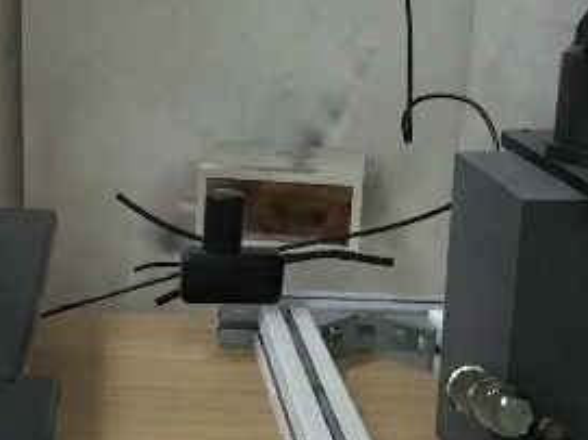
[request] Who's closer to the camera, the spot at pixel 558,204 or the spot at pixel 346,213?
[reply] spot at pixel 558,204
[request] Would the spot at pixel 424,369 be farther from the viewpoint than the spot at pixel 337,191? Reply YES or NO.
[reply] NO
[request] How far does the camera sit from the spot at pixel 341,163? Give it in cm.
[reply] 243
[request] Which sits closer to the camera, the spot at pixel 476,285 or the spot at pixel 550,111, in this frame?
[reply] spot at pixel 476,285
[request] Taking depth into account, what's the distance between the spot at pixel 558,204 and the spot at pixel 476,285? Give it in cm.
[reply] 10
